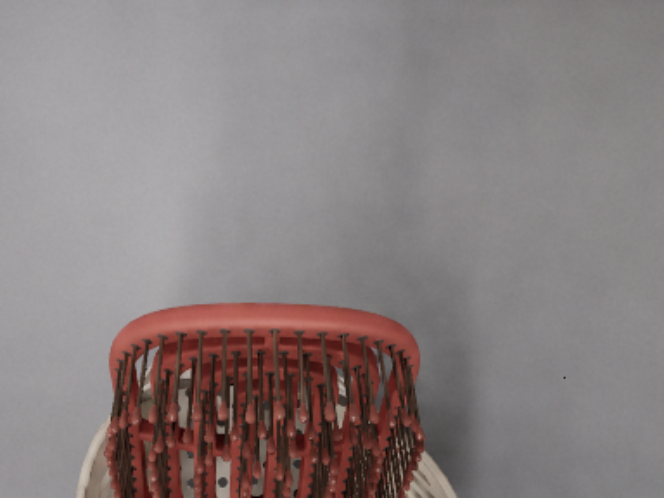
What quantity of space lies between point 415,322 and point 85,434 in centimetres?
13.9

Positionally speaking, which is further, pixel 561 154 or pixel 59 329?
pixel 561 154

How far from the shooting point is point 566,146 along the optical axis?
324 millimetres

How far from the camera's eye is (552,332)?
1.070 feet

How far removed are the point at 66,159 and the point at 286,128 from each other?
0.086 m

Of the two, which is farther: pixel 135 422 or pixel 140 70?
pixel 140 70

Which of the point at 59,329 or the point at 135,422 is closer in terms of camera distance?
the point at 135,422

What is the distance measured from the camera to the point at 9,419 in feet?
0.971

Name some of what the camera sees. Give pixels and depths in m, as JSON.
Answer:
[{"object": "pink hairbrush", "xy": [256, 336], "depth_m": 0.151}]

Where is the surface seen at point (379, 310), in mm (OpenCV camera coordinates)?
(19, 25, 316)

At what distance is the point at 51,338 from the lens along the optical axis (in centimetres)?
29.7

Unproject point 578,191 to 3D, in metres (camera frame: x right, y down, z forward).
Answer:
(0.101, -0.024, 0.326)

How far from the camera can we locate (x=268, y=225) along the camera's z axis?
30.8cm

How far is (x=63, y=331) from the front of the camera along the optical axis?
11.73 inches

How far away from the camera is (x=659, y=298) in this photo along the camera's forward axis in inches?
13.09

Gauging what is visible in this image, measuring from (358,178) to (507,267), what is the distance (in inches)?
2.81

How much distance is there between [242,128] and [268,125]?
0.41 inches

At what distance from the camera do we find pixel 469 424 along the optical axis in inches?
12.70
